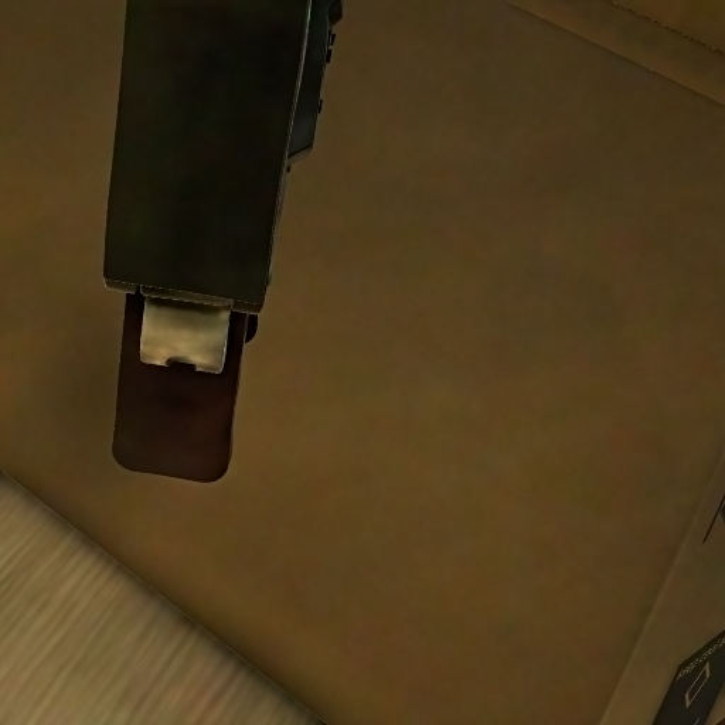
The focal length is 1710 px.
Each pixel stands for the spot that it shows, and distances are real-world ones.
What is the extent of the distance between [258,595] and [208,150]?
360 millimetres

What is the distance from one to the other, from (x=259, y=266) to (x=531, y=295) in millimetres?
257

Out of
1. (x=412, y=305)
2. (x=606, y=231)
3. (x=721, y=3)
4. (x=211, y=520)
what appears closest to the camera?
(x=721, y=3)

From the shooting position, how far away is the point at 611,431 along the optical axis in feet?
1.662

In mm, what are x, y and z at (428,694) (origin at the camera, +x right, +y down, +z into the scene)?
(22, 109, 561)

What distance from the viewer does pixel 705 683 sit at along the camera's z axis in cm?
61.8

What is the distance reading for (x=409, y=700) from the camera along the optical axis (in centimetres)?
56.6

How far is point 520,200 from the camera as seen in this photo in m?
0.514

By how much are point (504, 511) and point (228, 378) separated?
24.0cm

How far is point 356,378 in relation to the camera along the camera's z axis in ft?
1.839

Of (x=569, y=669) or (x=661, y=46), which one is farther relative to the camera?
(x=569, y=669)

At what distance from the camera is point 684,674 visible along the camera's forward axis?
585 mm

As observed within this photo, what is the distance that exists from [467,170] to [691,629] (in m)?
0.170

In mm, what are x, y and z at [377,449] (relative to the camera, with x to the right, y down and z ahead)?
(5, 29, 559)

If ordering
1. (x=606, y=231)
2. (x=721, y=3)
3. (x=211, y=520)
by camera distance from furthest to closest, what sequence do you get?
(x=211, y=520) → (x=606, y=231) → (x=721, y=3)

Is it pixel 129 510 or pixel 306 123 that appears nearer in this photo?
pixel 306 123

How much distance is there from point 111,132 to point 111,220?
35.8 cm

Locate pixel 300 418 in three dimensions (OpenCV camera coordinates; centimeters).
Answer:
(-2.1, 1.9, 57.7)

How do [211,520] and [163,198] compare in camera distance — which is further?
[211,520]

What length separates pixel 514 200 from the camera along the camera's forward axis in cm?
51.5

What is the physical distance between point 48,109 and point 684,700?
1.034 feet

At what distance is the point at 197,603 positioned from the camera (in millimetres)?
618

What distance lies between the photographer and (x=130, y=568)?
25.04 inches
